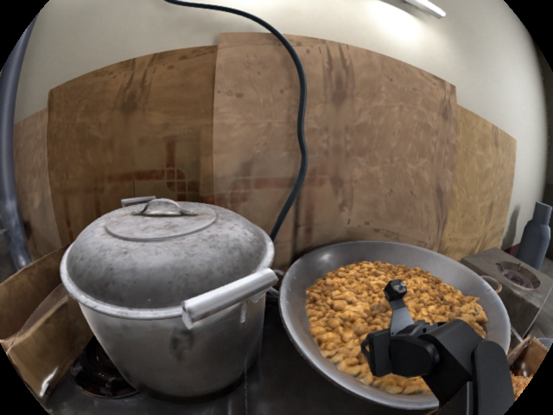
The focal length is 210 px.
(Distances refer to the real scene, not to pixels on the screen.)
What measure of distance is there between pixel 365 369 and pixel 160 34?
105.9 cm

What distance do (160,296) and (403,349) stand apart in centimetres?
28.9

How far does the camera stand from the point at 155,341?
20.1 centimetres

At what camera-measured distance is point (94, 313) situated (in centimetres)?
18.1

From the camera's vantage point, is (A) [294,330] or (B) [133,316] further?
(A) [294,330]

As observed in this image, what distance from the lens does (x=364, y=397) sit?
0.192 metres

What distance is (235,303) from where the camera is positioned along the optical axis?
0.190m

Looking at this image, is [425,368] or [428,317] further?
[428,317]

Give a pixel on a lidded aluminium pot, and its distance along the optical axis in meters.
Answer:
(173, 248), 0.253 meters

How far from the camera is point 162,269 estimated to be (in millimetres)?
219

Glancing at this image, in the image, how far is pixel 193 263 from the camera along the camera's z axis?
9.56 inches

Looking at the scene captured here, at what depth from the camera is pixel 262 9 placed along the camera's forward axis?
49.9cm

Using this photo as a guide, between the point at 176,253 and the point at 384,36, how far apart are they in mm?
960

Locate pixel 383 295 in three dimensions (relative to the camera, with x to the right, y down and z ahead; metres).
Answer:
(0.287, 0.236, 0.487)

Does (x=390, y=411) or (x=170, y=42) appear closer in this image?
(x=390, y=411)

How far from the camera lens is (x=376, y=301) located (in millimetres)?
459

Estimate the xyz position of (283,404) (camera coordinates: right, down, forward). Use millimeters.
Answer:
(15, 404, 303)

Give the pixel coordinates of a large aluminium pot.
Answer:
(220, 322)

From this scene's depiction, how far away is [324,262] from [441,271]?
1.384 feet
